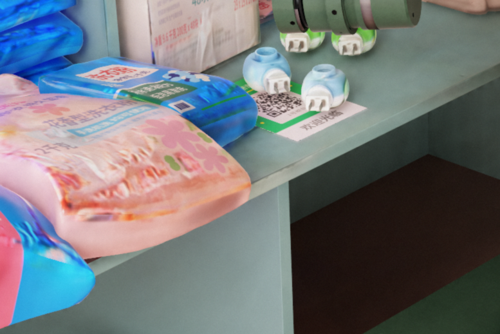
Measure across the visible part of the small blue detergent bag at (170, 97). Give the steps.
True size ≈ 22.2 cm
Endpoints: (67, 67), (256, 122)
Size in the image = √((256 − 67)² + (122 − 67)²) = 197 px
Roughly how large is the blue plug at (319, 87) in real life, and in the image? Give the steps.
True size ≈ 5.6 cm
Endpoints: (301, 87), (349, 87)
Size in the image = 349 − 301 = 48 px
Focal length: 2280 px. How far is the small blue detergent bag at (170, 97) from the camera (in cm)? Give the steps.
Distance = focal length × true size ÷ size in the image = 2280 × 22.2 ÷ 197 = 256.9 cm
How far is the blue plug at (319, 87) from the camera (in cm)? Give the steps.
Distance = focal length × true size ÷ size in the image = 2280 × 5.6 ÷ 48 = 266.0 cm
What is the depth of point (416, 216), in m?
3.564
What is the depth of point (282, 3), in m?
2.177
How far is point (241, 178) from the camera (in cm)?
242.3
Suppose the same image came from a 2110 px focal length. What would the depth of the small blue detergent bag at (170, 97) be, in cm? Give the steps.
Distance = focal length × true size ÷ size in the image = 2110 × 22.2 ÷ 197 = 237.8 cm
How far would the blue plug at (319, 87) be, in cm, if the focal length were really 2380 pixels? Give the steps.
Distance = focal length × true size ÷ size in the image = 2380 × 5.6 ÷ 48 = 277.7 cm
